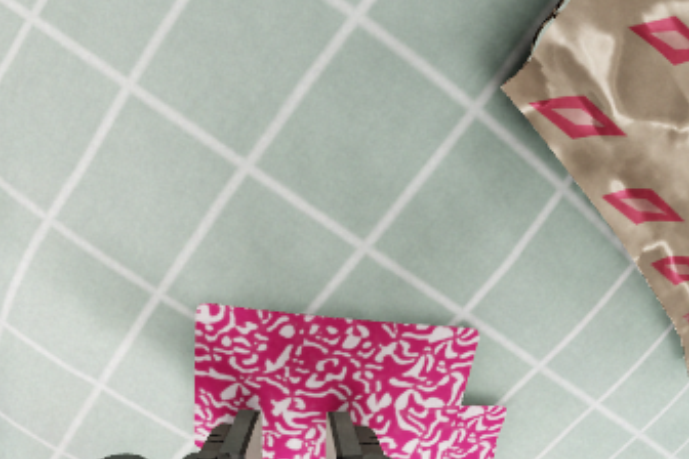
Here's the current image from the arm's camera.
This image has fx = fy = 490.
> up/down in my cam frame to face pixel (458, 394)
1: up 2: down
1
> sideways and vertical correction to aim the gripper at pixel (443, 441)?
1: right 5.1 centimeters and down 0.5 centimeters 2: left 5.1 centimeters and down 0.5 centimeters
1
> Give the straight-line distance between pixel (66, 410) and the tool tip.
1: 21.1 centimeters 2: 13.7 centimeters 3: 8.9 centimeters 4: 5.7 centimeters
3
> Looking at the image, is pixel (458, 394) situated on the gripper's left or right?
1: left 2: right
2
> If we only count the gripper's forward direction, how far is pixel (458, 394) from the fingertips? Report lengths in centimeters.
0.6 centimeters
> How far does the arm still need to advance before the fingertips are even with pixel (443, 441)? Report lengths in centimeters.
1.2 centimeters
